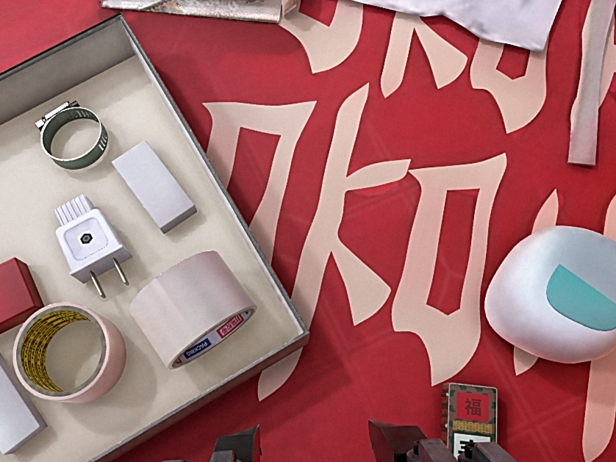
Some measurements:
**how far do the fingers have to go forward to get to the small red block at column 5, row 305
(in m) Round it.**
0.07

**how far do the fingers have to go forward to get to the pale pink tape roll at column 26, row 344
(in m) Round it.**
0.06

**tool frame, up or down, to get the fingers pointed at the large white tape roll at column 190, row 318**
up

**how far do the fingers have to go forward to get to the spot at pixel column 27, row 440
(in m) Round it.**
0.07

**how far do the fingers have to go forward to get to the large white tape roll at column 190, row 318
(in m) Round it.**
0.03

